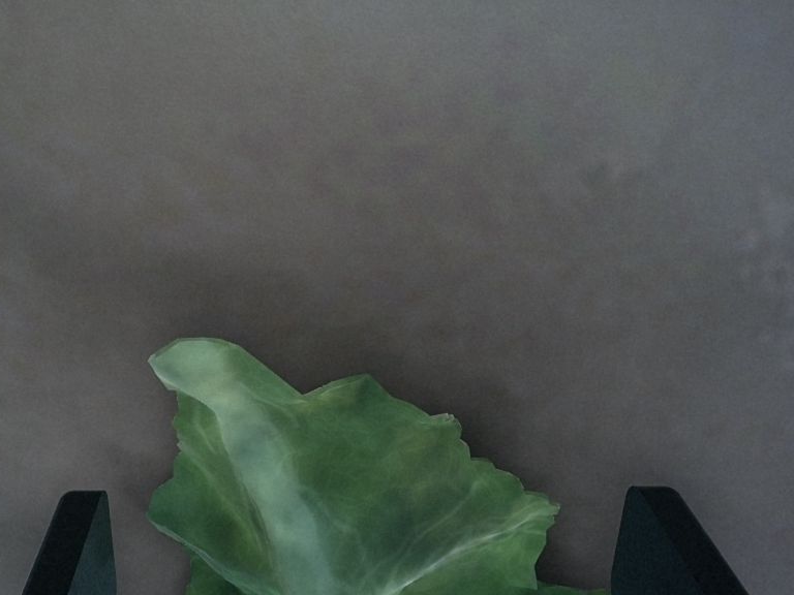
* **end effector to the surface at column 590, row 28 axial (cm):** 0.9
* **approach-axis distance from fingertips to the surface at column 143, row 433 (cm):** 1.0
* **the surface at column 590, row 28 horizontal side vs hand:** right
* **the surface at column 143, row 433 in-plane fingertip correction (cm; count left and up as positive):** (3.6, 0.7)
